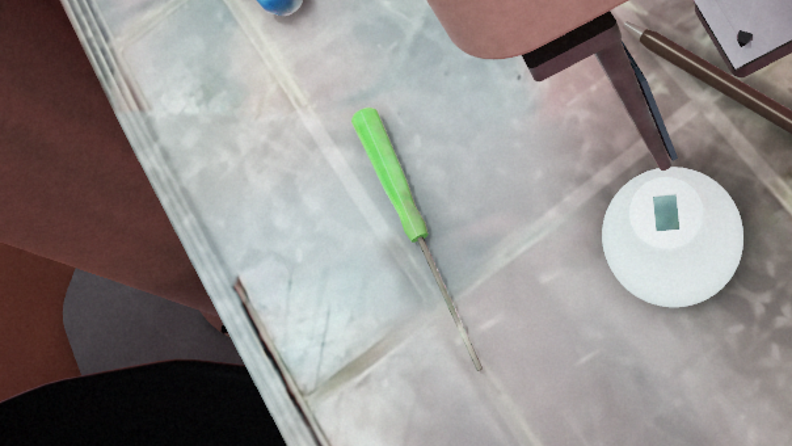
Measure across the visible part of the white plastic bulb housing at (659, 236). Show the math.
True size: about 5.7 cm
Endpoints: (602, 236), (743, 236)
Size in the image = 743 - 602 = 141 px
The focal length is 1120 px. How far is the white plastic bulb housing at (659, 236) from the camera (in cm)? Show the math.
Depth = focal length * true size / size in the image = 1120 * 5.7 / 141 = 45.3 cm
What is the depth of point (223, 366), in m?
0.825
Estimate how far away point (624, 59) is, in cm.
32.1
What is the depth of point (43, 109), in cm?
71.1
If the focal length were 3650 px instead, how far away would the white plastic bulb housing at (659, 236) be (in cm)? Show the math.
Depth = focal length * true size / size in the image = 3650 * 5.7 / 141 = 147.6 cm
